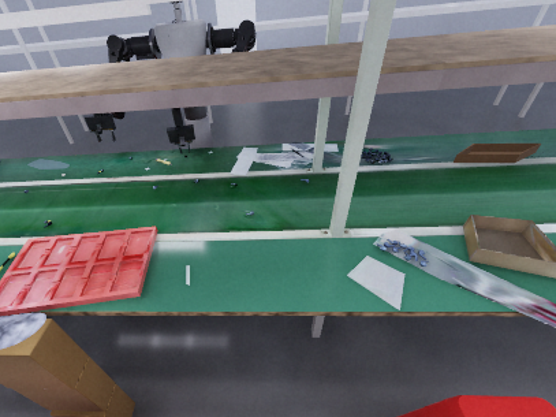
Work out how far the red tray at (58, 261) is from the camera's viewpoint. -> 86.3 centimeters.
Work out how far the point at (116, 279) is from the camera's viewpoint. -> 82.5 centimeters.
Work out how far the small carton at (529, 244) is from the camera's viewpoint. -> 103.2 centimeters.
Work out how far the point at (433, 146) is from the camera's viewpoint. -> 156.8 centimeters.
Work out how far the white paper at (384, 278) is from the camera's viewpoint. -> 90.3 centimeters.
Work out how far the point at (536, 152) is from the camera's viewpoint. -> 152.0 centimeters.
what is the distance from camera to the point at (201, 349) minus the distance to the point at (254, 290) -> 58.7 centimeters.
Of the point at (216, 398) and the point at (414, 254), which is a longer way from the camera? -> The point at (216, 398).
